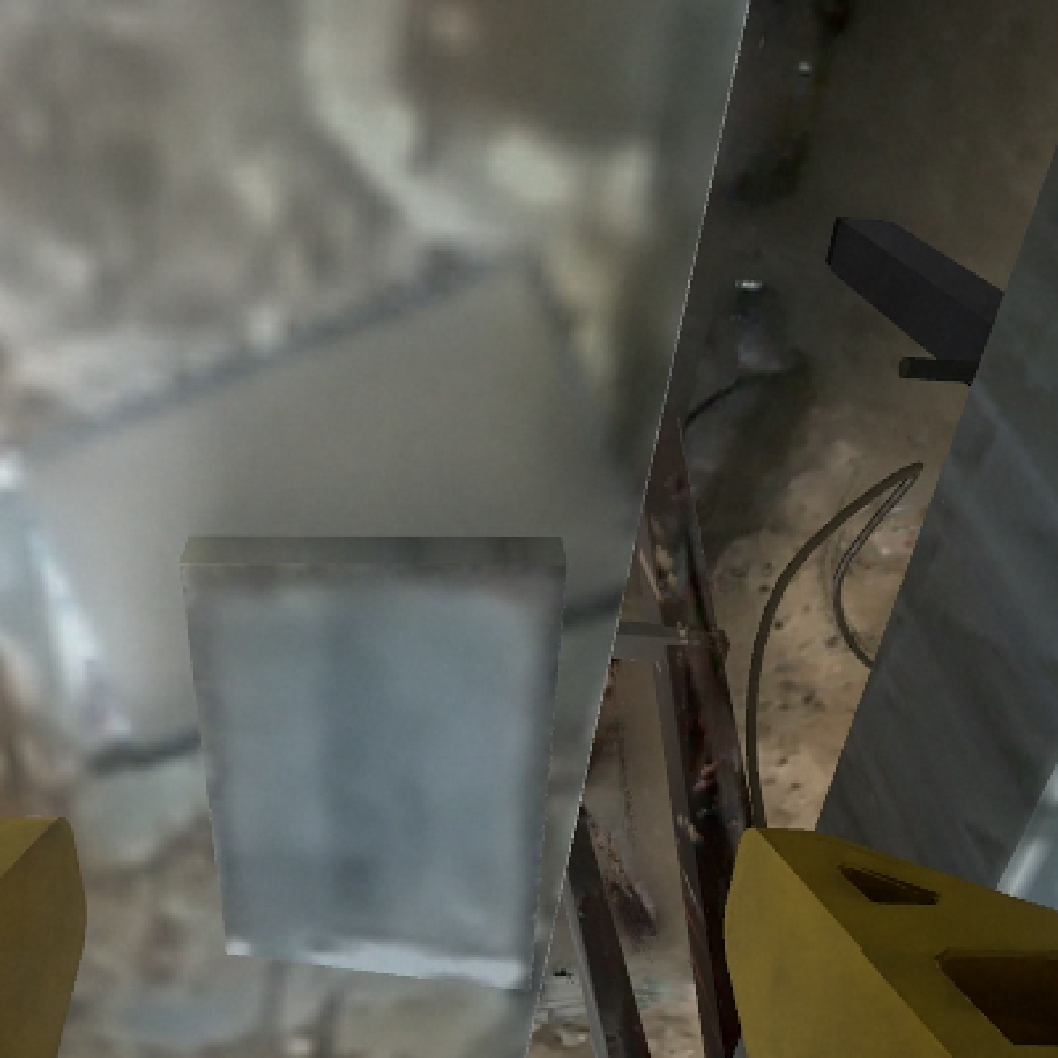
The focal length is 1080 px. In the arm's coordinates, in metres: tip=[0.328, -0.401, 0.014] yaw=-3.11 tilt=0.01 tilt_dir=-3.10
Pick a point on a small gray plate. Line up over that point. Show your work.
Small gray plate: pixel (329, 850)
Spot straight below the gripper: (405, 813)
Error right in the picture ≈ -0.007 m
Error up in the picture ≈ -0.005 m
Picture right, in the arm's axes = (cos(yaw), sin(yaw)) = (cos(-3.11), sin(-3.11)) = (-1.000, -0.032)
Picture up, in the arm's axes = (-sin(yaw), cos(yaw)) = (0.032, -1.000)
Move = error right · picture right + error up · picture up = -0.007 · (-1.000, -0.032) + (-0.005) · (0.032, -1.000) = (0.007, 0.005) m
Goal = tip + move = (0.328, -0.401) + (0.007, 0.005) = (0.335, -0.396) m
Distance to move = √(0.007² + 0.005²) = 0.009 m
Lined up before moving (within 0.02 m)? 0.009 < 0.02, so yes
